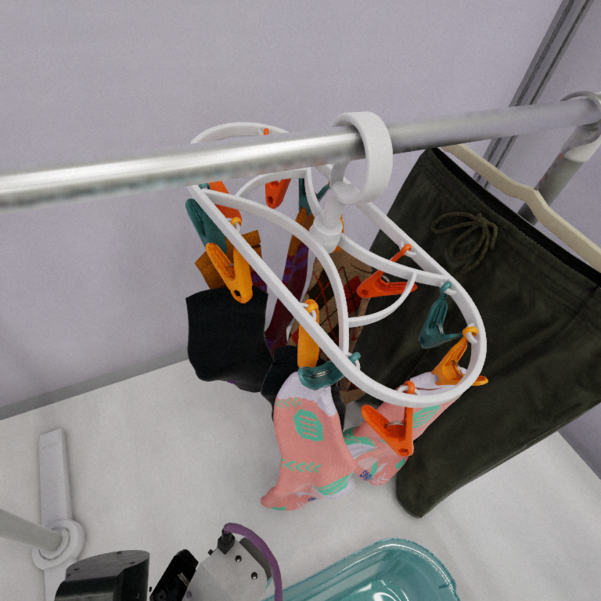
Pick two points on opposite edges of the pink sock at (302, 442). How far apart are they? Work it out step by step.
Physical span: about 7.3 cm
Opposite edges: (277, 439), (348, 450)
Apparent span = sqrt((348 - 277)^2 + (450 - 439)^2) = 72 px
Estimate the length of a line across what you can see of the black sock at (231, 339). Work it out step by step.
Physical span: about 8.3 cm
Opposite edges: (187, 342), (265, 338)
Apparent span = sqrt((265 - 187)^2 + (342 - 338)^2) = 78 px
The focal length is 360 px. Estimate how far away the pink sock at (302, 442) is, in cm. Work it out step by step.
Distance = focal length * physical span / apparent span = 360 * 7.3 / 72 = 36.5 cm
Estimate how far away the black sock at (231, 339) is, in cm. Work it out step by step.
Distance = focal length * physical span / apparent span = 360 * 8.3 / 78 = 38.3 cm
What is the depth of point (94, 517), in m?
0.571
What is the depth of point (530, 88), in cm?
62.6
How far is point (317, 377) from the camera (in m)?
0.285
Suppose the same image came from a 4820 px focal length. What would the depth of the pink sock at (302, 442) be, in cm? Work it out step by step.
Distance = focal length * physical span / apparent span = 4820 * 7.3 / 72 = 488.7 cm
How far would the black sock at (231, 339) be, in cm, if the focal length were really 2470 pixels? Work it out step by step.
Distance = focal length * physical span / apparent span = 2470 * 8.3 / 78 = 262.8 cm
